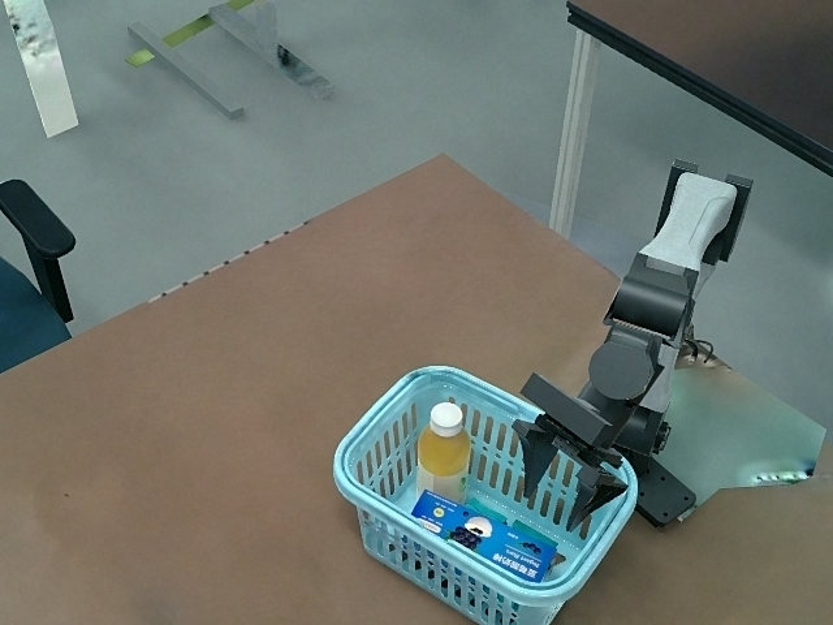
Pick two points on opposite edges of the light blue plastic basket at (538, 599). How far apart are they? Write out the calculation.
Physical size ≈ 33.0 cm
Opposite edges: (360, 419), (594, 568)
Size in the image = √((594 - 360)² + (568 - 419)²) = 277 px
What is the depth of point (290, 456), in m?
1.589
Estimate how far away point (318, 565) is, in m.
1.468
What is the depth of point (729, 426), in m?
1.605
